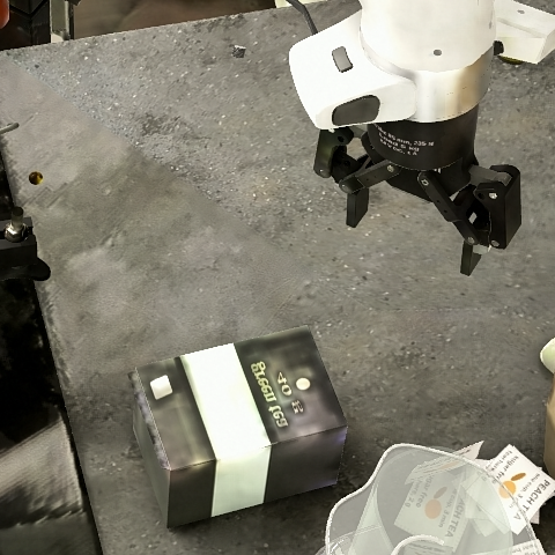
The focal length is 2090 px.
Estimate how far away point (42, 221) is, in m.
1.628
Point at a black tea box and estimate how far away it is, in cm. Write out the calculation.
Pixel: (244, 420)
Edge pixels: (140, 450), (337, 398)
Apparent size = √((337 - 140)² + (450 - 398)²) = 204 px
True size ≈ 15.1 cm
Distance from the camera = focal length · true size / apparent size = 2090 · 15.1 / 204 = 154.7 cm
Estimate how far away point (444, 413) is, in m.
1.569
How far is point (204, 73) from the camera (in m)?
1.726
